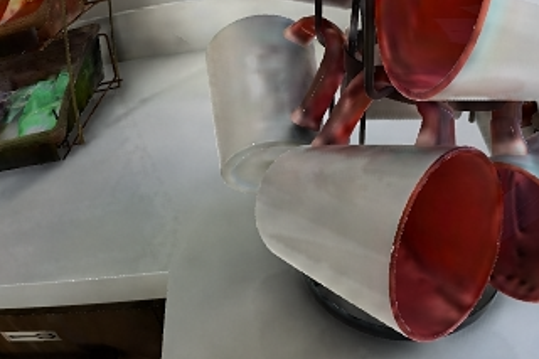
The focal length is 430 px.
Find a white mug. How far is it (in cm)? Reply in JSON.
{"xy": [435, 199], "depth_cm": 23.4}
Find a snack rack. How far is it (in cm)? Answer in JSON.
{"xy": [24, 42], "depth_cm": 43.3}
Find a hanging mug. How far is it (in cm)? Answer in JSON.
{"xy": [265, 93], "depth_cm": 26.9}
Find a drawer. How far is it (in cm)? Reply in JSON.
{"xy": [26, 339], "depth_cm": 39.0}
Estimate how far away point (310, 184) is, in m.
0.202
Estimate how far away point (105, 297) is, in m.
0.376
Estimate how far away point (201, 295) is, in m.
0.348
